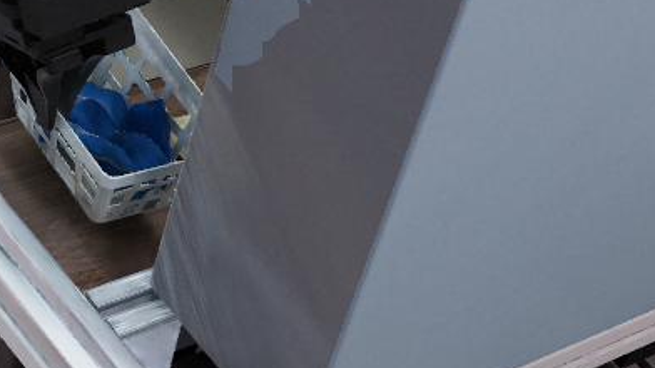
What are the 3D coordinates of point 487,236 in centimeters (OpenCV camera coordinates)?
(8.7, 2.9, 134.1)

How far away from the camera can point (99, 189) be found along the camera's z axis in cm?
147.6

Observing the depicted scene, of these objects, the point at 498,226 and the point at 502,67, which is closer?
the point at 502,67

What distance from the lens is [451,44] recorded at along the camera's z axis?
3.875 ft

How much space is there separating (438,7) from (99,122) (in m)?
0.414

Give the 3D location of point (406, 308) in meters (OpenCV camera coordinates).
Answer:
(0.043, 0.068, 1.341)

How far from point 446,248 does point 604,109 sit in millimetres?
113

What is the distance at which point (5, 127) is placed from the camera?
1.587m

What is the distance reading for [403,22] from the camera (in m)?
1.204

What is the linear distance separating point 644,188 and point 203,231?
257 millimetres

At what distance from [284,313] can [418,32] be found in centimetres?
22.6

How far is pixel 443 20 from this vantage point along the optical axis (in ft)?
3.870

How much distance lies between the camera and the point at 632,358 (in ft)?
5.228

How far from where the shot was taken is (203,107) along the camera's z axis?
136.4 centimetres

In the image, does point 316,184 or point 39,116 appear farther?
point 39,116

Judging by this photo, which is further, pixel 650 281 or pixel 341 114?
pixel 650 281

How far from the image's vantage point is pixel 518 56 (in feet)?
4.026
